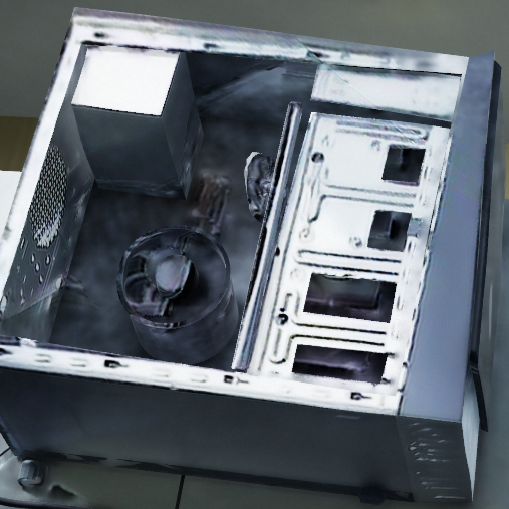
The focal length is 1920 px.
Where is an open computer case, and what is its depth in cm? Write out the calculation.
Position in the image: (157, 316)
Opposite edges: (3, 232), (500, 285)
Size in the image = sqrt((500 - 3)^2 + (285 - 232)^2) = 500 px
Real size: about 41.3 cm
Depth = focal length * real size / size in the image = 1920 * 41.3 / 500 = 158.6 cm
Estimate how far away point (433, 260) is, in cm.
154.3
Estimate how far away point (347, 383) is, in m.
1.50
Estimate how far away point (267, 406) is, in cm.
149.7
